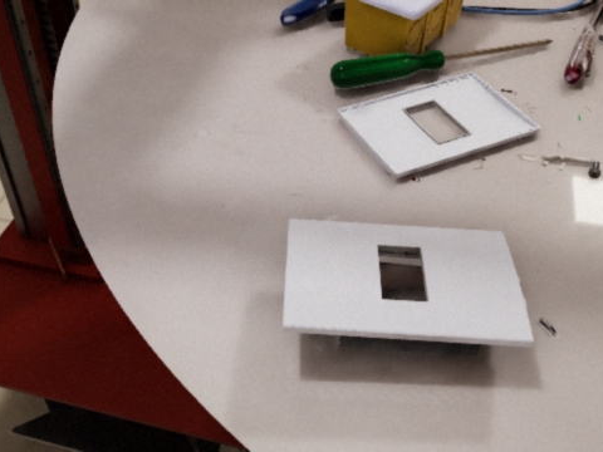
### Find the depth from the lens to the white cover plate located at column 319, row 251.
Approximately 37.7 cm.

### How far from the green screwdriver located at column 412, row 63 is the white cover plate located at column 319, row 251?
I get 23.1 cm.

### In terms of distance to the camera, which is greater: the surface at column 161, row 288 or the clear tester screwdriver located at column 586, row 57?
I'd go with the clear tester screwdriver located at column 586, row 57.

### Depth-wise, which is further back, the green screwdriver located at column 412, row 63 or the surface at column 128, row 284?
It's the green screwdriver located at column 412, row 63.

